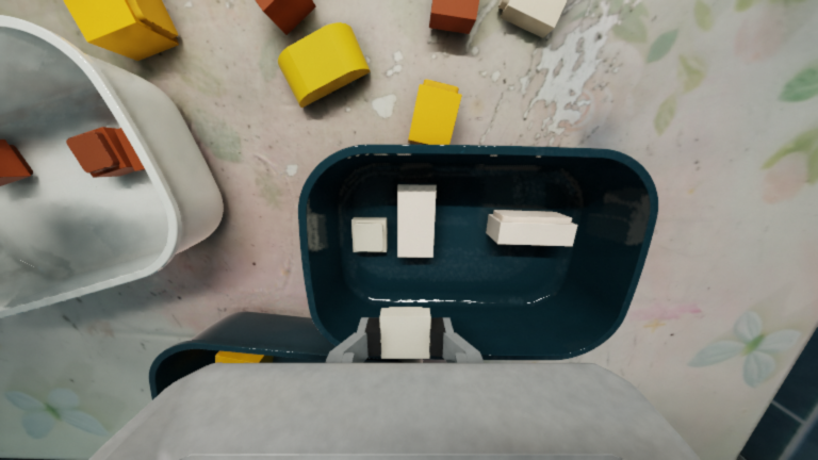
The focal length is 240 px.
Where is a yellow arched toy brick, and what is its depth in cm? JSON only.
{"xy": [332, 48], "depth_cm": 16.9}
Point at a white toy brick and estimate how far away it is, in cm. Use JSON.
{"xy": [396, 330], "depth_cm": 14.9}
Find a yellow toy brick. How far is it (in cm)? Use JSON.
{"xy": [427, 109], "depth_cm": 17.3}
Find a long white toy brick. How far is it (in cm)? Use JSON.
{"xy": [409, 231], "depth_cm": 20.5}
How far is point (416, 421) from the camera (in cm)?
8.7
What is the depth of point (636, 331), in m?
0.265
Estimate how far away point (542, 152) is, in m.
0.149
